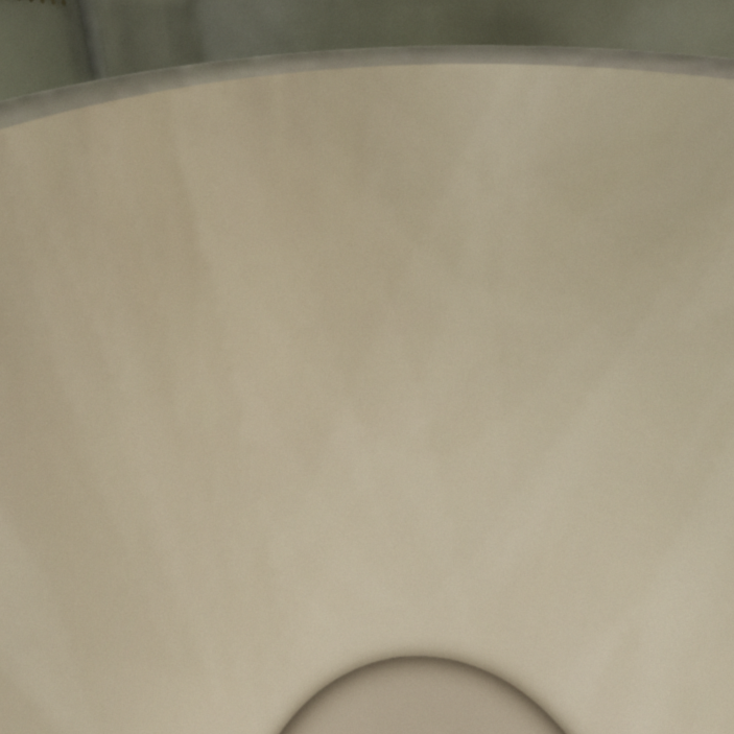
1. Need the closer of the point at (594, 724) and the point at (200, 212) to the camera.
the point at (200, 212)
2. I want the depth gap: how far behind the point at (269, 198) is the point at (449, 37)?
16.5 cm
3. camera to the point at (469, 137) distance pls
6.7 cm
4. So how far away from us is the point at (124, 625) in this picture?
6.4 cm
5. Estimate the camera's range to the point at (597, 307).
7.2 cm
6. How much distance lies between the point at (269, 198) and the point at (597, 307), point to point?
4.1 cm
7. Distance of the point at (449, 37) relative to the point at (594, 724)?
22.8 cm
